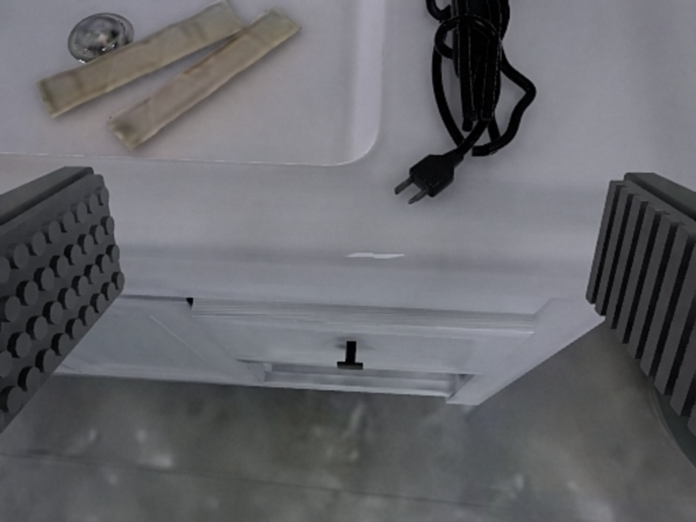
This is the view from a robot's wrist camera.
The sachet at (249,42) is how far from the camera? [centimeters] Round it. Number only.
54

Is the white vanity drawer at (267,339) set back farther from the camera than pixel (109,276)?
Yes.

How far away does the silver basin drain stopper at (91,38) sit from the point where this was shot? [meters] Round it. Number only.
0.55

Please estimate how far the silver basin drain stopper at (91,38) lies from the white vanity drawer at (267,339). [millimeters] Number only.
352

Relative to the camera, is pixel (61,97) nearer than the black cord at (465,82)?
No.

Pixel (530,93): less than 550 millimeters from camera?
Yes.

